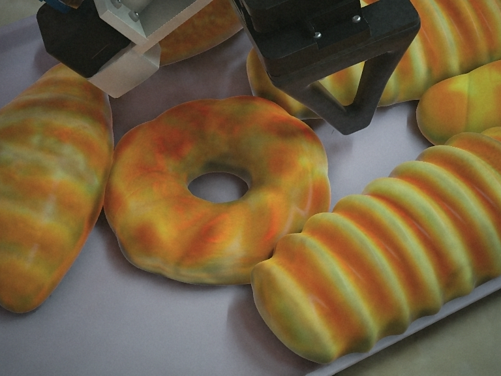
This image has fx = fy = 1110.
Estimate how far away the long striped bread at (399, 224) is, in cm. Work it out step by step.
Physical size ≈ 6.2 cm
Opposite edges: (373, 179), (446, 302)
Apparent size = √((446 - 373)² + (302 - 179)²) = 143 px
Distance from the camera = focal length · physical size / apparent size = 1110 · 6.2 / 143 = 48.1 cm
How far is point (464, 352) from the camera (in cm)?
46.9
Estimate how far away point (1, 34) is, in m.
0.590
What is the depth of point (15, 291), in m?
0.475
